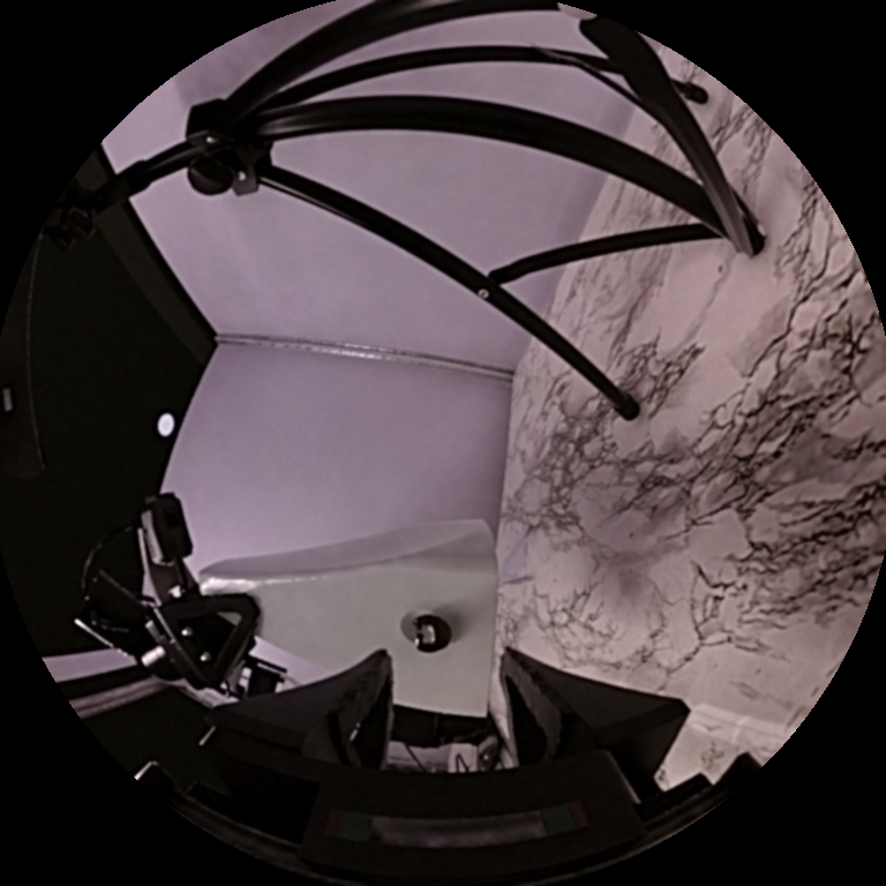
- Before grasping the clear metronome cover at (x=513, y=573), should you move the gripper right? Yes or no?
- Yes.
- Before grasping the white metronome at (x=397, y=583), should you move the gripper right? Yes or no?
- No.
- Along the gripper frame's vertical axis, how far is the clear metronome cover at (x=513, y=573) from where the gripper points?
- Down by 9.6 cm.
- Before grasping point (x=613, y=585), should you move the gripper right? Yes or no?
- Yes.
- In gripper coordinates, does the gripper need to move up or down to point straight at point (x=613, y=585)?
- Down.
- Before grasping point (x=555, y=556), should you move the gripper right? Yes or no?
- Yes.
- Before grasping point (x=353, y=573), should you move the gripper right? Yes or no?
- No.
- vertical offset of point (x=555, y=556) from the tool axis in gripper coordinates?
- Down by 4.1 cm.
